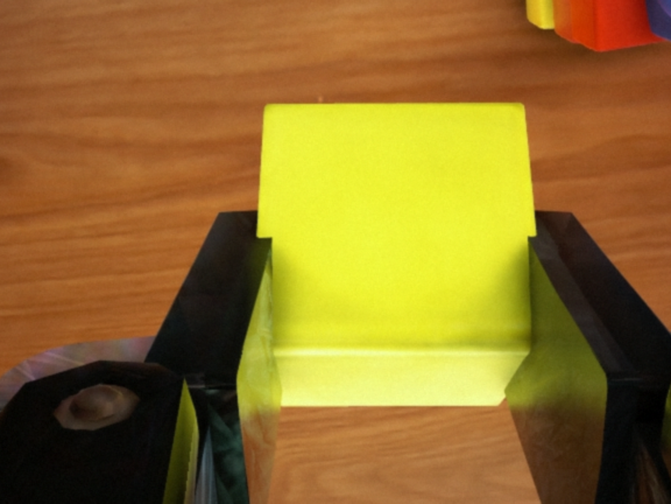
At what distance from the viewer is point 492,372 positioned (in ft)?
0.261

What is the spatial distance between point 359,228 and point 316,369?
1.6 cm

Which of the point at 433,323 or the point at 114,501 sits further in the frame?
the point at 433,323

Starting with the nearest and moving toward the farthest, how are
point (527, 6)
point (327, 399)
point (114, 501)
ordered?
1. point (114, 501)
2. point (327, 399)
3. point (527, 6)

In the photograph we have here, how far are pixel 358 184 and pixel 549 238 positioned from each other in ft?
0.067

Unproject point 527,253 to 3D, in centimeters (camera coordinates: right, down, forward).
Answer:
(2.0, 0.0, 7.5)

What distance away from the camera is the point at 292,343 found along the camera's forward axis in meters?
0.072

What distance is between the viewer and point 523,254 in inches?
2.94

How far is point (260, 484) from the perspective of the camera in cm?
6.4

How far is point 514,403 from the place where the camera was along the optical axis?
0.081 meters

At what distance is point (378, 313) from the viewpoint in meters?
0.073

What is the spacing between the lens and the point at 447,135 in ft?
0.263

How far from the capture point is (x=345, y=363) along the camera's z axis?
0.076m

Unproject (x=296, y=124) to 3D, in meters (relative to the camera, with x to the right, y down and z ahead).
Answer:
(-0.004, -0.014, 0.081)

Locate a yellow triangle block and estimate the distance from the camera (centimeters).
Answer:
(360, 222), 7.7 centimeters

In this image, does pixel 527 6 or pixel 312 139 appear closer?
pixel 312 139
